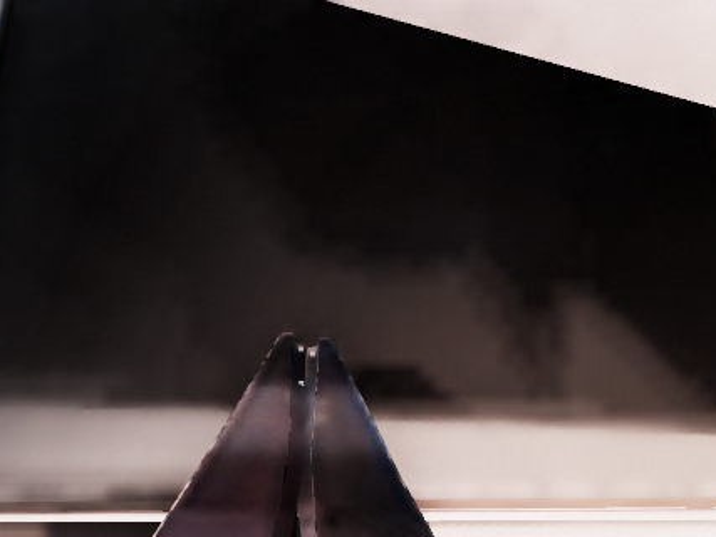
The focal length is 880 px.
Prompt: What's the depth to the point at (713, 448), in cm?
Response: 9.2 centimetres

Prompt: Checking: how far is the point at (632, 291) from my camera right now, in cm?
Response: 10.1 centimetres

Prompt: For this photo, is the point at (243, 413) or the point at (515, 79) closer to the camera?
Response: the point at (243, 413)

Prompt: depth of the point at (113, 22)
I need it in cm.
Response: 11.8 centimetres

Prompt: Find the distance between the point at (713, 430) and the camera. I need it in cm.
Response: 9.3 centimetres

Prompt: Kindly provide the distance between the point at (713, 448) and the point at (632, 291). I need it in cm.
Response: 1.9 centimetres

